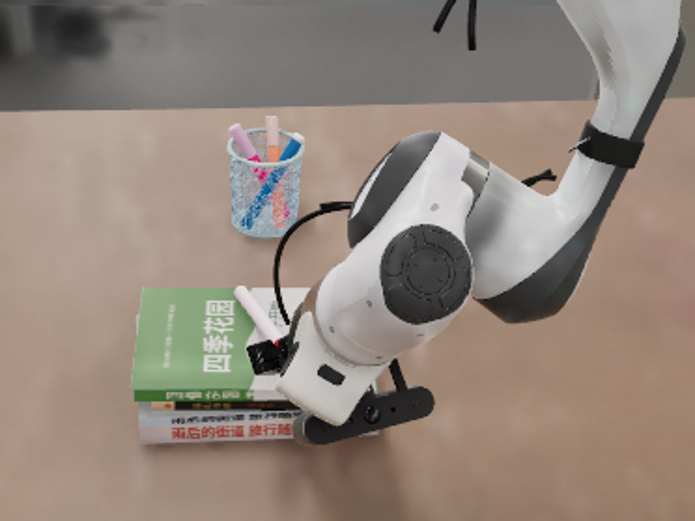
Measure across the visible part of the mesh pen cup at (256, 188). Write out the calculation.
Physical size ≈ 8.0 cm
Endpoints: (231, 186), (298, 193)
Size in the image = sqrt((298 - 231)^2 + (193 - 186)^2) = 67 px
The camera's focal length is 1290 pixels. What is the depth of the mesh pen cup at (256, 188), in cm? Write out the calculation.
Depth = focal length * physical size / size in the image = 1290 * 8.0 / 67 = 154.0 cm
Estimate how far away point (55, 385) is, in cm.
131.6
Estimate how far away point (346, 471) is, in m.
1.24
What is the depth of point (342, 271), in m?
0.97
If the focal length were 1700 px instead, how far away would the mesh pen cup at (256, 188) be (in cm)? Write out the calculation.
Depth = focal length * physical size / size in the image = 1700 * 8.0 / 67 = 203.0 cm
